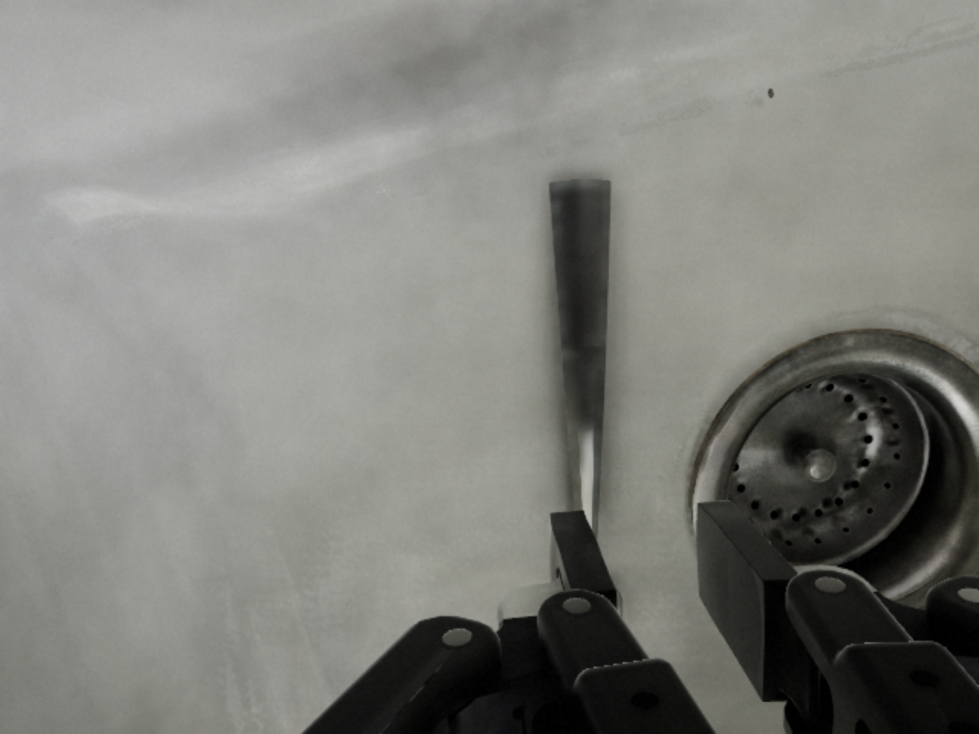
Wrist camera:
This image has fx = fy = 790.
Depth reading at the spot at column 427, row 490 in cm? Number only. Answer: 26.2
For the fingers to point straight at the spot at column 311, row 219, how much horizontal and vertical travel is needed in cm? Number only. Use signs: + is right and down. Answer: -8.4, -6.6
How would you describe where the spot at column 839, row 357 is, relative to the fingers, on all three gripper axes in cm? Number only. Use signs: + is right and down and forward. Answer: +8.7, -2.1, +9.8
which way to nudge the arm for the spot at column 427, row 490, left or right Answer: left
What distance along the pointing axis separates the jaws from the spot at column 311, row 219 in cm? Number only. Answer: 10.0
